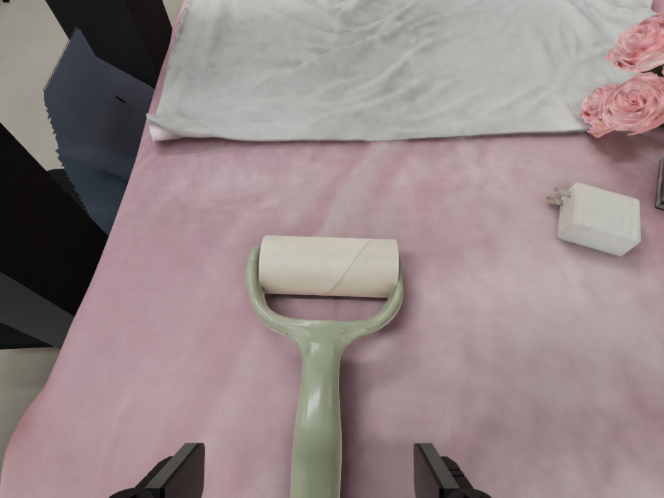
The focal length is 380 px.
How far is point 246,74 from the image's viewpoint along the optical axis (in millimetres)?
433

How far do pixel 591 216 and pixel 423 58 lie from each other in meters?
0.264

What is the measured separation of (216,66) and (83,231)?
32.2cm

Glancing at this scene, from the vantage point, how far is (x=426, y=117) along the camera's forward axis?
0.395 metres

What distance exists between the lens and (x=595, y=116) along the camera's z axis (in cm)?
36.8

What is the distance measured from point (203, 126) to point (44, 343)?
78.6cm

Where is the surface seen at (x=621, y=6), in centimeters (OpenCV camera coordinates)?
(39.1, -32.7, 50.9)

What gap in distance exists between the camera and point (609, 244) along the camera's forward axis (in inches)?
12.14

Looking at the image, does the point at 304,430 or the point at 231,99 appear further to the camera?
the point at 231,99

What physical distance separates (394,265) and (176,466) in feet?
0.581

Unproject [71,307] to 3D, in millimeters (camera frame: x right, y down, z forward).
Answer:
(-374, 84, 541)

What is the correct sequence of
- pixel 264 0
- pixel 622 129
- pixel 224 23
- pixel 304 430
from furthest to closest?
pixel 264 0 → pixel 224 23 → pixel 622 129 → pixel 304 430

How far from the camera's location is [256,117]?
39.8cm

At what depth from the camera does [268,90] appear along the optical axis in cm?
41.9

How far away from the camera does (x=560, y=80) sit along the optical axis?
431mm

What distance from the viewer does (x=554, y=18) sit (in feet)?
1.635

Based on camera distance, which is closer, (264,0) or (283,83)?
(283,83)
